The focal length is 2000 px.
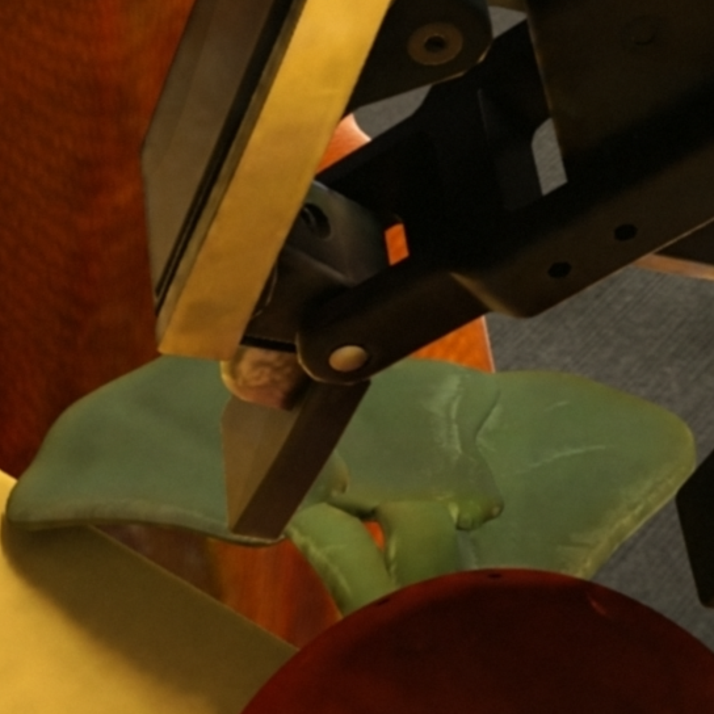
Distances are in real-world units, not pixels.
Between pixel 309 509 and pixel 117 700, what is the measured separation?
5.2cm

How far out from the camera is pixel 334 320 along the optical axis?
9.41 inches

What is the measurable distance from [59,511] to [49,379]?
40.2 cm

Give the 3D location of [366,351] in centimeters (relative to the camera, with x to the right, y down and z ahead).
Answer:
(0.1, -0.1, 24.3)

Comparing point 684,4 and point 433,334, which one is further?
point 433,334

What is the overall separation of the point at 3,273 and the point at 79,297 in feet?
0.100

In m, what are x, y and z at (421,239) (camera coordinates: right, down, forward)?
(0.008, -0.015, 0.251)

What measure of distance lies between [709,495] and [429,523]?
4.3 centimetres

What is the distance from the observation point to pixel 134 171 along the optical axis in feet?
2.253

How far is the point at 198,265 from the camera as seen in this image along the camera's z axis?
22.2 centimetres

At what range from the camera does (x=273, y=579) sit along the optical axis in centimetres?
58.8

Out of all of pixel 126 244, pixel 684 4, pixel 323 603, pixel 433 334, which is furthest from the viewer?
pixel 126 244

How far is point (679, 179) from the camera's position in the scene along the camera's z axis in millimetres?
219

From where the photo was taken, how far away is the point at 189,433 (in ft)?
1.137

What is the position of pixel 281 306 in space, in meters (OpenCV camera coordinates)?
(-0.009, -0.006, 0.243)

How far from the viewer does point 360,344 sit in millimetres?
242

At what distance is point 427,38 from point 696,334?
1.308 meters

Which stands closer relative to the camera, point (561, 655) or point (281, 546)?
point (561, 655)

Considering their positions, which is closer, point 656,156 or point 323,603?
point 656,156

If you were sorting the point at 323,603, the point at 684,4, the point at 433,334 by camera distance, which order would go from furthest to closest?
the point at 323,603
the point at 433,334
the point at 684,4

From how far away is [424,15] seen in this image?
0.202m

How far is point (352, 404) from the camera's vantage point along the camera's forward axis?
0.255 meters

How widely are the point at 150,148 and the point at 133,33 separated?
0.438 meters
